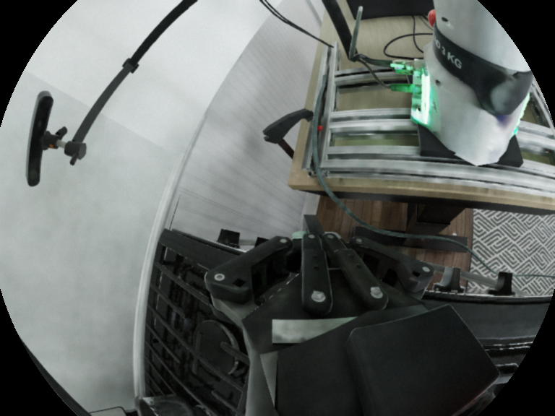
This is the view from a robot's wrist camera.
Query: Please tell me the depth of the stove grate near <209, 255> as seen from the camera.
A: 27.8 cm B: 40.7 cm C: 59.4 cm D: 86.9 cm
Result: A: 27.8 cm
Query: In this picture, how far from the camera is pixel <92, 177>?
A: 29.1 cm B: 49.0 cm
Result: A: 29.1 cm
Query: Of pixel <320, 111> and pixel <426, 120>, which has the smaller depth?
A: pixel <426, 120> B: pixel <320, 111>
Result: A: pixel <426, 120>
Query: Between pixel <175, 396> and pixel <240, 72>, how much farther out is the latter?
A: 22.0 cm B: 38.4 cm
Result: B: 38.4 cm
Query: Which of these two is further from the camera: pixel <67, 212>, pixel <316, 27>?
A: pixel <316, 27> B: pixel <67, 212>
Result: A: pixel <316, 27>
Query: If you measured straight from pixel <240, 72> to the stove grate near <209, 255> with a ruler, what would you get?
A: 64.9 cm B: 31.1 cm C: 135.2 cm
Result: A: 64.9 cm
